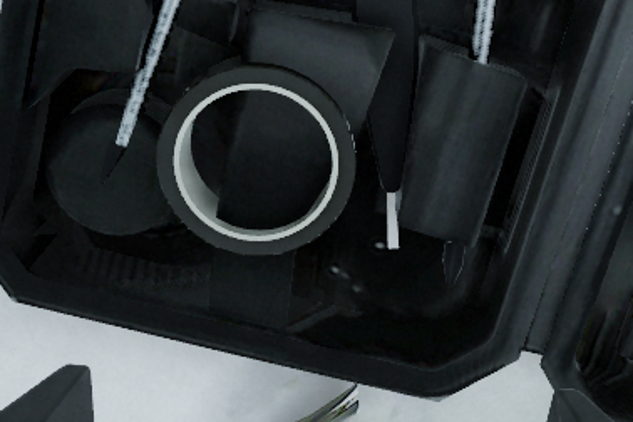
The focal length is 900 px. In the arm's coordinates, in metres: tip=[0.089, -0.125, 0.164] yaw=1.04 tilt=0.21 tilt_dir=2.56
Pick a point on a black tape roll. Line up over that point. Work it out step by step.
Black tape roll: at (181, 183)
Where the gripper would land: (329, 142)
Gap right in the picture ~ -0.037 m
Gap up in the picture ~ -0.014 m
Picture right, in the arm's axes = (cos(yaw), sin(yaw)) = (cos(1.04), sin(1.04)) = (0.506, 0.862)
Picture up, in the arm's axes = (-sin(yaw), cos(yaw)) = (-0.862, 0.506)
Move = gap right * picture right + gap up * picture up = -0.037 * (0.506, 0.862) + (-0.014) * (-0.862, 0.506) = (-0.007, -0.039) m
New position = tip + move = (0.089, -0.125) + (-0.007, -0.039) = (0.082, -0.164) m
Distance to move = sqrt((-0.007)**2 + (-0.039)**2) = 0.040 m
Lined up before moving (within 0.02 m)? 0.040 >= 0.02, so no
